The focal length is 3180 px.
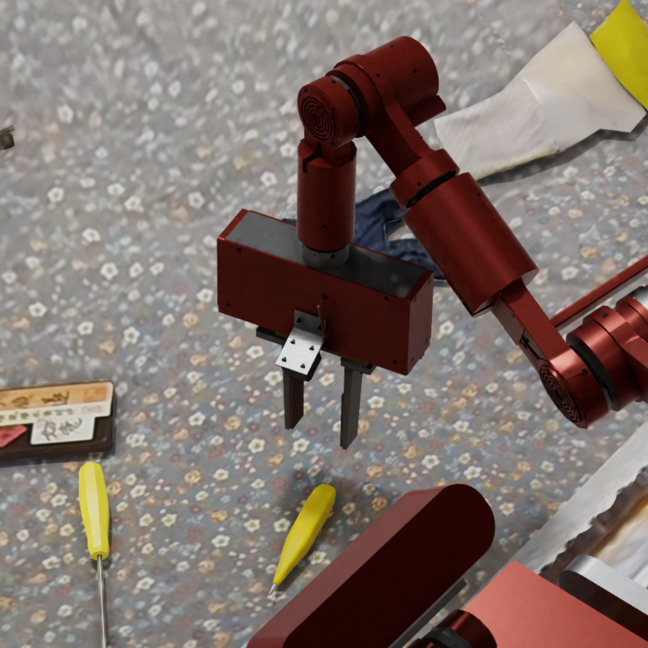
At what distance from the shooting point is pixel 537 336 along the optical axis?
2.27 m

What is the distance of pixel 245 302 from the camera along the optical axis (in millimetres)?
2441

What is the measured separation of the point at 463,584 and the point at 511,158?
1.09m

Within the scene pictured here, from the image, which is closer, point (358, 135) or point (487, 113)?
point (358, 135)

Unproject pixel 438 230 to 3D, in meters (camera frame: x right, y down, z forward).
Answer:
(0.083, -0.067, 2.286)

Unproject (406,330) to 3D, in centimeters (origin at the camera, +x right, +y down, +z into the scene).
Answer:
(6.2, 0.5, 237.9)

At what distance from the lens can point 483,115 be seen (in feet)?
9.10

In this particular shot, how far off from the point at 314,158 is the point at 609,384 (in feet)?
0.90

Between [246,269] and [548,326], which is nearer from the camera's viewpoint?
[548,326]

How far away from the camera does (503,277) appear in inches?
89.46

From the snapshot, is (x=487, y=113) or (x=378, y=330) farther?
(x=487, y=113)

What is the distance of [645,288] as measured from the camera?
90.09 inches

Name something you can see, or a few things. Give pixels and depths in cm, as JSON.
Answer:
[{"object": "yellow curved rectangle", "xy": [622, 52], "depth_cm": 279.9}, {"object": "yellow handled screwdriver", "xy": [99, 544], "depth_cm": 250.3}, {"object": "off-white cloth", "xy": [579, 106], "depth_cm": 276.8}]

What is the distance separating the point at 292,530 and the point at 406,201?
1.060 ft

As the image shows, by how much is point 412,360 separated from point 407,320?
4.7 centimetres

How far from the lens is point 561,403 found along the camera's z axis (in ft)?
7.51

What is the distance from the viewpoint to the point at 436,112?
92.31 inches

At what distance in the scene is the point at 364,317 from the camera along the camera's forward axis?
239.1 cm
